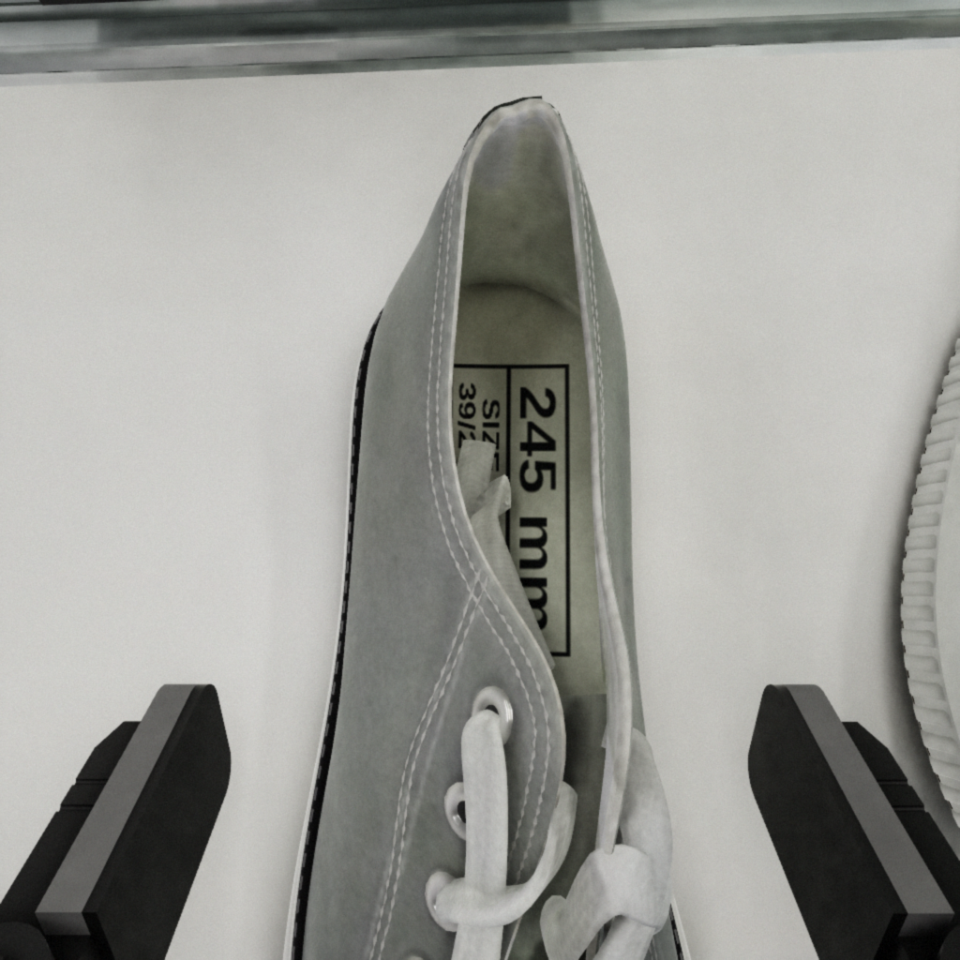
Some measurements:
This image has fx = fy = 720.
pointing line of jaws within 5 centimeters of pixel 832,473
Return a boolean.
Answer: False
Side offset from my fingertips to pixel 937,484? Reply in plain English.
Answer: It's 11.1 centimeters right.
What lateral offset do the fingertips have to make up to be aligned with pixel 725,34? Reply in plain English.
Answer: Looks like 8.0 centimeters right.
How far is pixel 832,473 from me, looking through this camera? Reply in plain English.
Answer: It's 18.8 centimeters away.
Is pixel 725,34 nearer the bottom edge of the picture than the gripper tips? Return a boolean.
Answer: False.
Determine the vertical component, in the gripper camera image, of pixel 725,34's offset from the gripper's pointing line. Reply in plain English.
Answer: I'd say 11.0 centimeters up.
